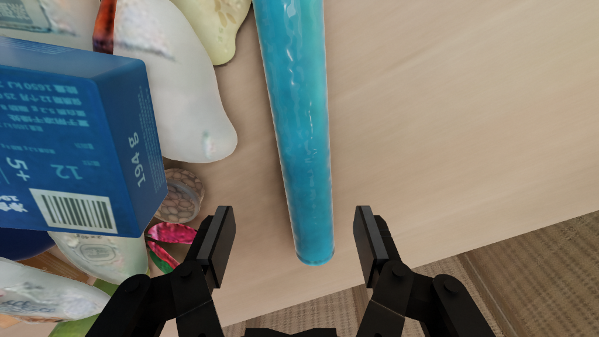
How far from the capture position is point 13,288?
0.205 m

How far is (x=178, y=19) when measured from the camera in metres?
0.161

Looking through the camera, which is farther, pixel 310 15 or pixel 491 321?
pixel 491 321

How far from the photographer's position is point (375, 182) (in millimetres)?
270

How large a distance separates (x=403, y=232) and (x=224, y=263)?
24.9cm

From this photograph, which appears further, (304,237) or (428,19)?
(304,237)

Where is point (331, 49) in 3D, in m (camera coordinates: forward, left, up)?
(0.199, -0.026, 0.094)

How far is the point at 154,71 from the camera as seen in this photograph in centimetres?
15.6

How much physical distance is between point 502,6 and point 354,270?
1.045ft

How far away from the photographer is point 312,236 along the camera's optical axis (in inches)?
9.82

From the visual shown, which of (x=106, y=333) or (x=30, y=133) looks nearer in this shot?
(x=106, y=333)

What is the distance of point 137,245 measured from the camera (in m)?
0.263

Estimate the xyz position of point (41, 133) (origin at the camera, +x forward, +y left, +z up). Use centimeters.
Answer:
(12.2, 12.4, 1.7)

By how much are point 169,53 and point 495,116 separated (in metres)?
0.269

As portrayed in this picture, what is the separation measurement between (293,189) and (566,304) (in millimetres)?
1007

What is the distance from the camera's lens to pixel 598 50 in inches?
7.85

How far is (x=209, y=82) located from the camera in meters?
0.185
